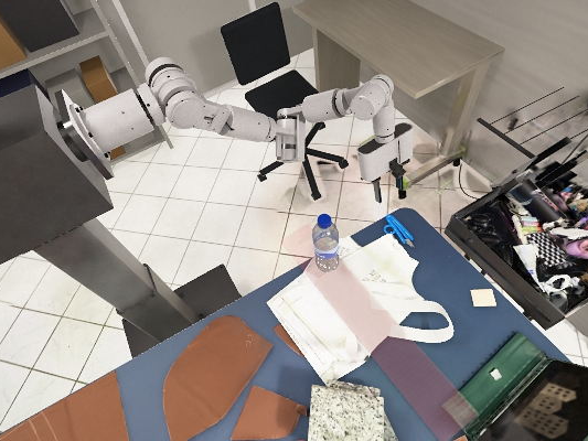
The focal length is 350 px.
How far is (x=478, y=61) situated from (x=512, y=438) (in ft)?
5.39

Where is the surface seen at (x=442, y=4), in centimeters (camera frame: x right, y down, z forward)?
(79.8, -116.2, 195.7)

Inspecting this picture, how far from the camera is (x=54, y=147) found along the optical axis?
0.62 metres

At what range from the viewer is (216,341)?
89.2 centimetres

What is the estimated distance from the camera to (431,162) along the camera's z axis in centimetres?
229.6

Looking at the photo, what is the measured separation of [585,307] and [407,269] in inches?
47.41

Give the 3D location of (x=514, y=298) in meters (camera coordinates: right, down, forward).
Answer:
(0.722, 0.255, 1.205)

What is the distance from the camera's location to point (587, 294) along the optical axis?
113.9cm

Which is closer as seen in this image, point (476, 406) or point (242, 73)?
point (476, 406)

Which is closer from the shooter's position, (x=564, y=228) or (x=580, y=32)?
(x=564, y=228)

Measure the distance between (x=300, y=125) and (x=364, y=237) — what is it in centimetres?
36.1

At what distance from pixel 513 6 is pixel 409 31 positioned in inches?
18.67

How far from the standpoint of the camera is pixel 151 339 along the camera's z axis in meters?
1.65

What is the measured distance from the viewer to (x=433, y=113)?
7.964 feet

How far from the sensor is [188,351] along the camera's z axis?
0.89 metres

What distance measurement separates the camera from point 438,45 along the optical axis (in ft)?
6.05

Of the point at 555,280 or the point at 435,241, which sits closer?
the point at 435,241
